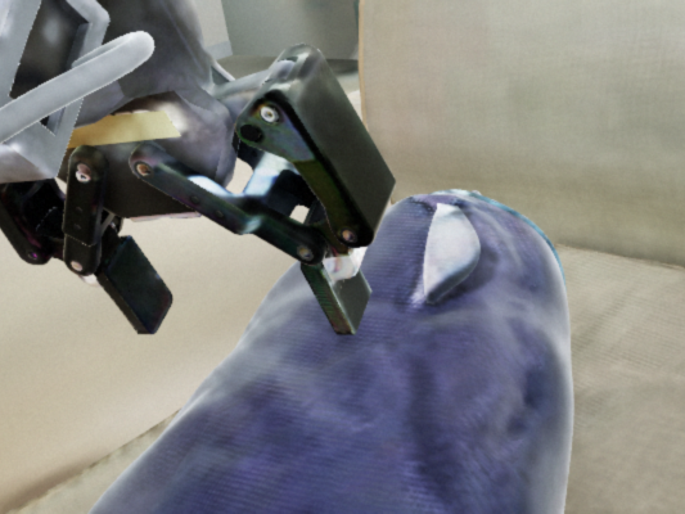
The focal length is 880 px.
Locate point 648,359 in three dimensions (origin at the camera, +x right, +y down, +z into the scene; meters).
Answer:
(0.218, 0.073, 0.635)

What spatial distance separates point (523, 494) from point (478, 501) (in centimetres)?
2.5

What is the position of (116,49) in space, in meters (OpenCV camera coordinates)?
(-0.032, -0.029, 0.124)

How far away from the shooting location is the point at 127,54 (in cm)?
12.4

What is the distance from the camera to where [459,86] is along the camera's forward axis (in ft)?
2.633

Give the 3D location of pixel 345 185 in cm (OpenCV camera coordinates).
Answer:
(0.1, -2.1, 25.7)

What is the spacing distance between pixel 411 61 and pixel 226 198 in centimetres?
59.0

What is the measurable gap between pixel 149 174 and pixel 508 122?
0.557m

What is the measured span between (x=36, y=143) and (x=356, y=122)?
0.129 meters

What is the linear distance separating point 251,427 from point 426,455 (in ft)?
0.239

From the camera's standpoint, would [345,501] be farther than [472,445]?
No

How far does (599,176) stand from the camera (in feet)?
2.455

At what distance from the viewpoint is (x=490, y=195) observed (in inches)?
33.76

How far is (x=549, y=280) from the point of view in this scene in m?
0.490

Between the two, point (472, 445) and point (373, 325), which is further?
point (373, 325)

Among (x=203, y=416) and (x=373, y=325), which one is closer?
(x=203, y=416)

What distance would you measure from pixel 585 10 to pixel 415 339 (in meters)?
0.416

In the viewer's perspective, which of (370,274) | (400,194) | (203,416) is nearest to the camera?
(203,416)

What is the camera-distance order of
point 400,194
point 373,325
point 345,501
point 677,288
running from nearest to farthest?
point 345,501, point 373,325, point 677,288, point 400,194

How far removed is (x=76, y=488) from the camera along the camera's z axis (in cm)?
68.4

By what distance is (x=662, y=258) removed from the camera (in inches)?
30.47

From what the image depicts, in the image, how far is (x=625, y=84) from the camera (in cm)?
69.6

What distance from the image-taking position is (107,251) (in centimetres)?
33.8
